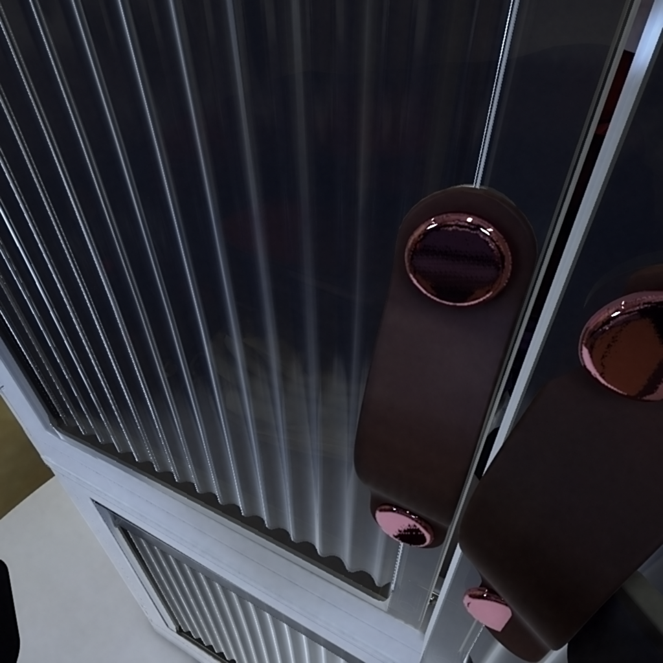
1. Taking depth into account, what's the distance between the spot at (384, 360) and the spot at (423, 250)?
0.8 in
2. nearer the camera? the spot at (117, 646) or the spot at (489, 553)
the spot at (489, 553)
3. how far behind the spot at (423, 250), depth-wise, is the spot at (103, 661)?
13.1 in
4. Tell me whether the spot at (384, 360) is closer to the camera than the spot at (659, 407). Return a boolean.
false
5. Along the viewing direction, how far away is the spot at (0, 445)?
57.9 in
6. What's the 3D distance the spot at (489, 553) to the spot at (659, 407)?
1.4 in
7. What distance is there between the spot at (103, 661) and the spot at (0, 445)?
56.1 in
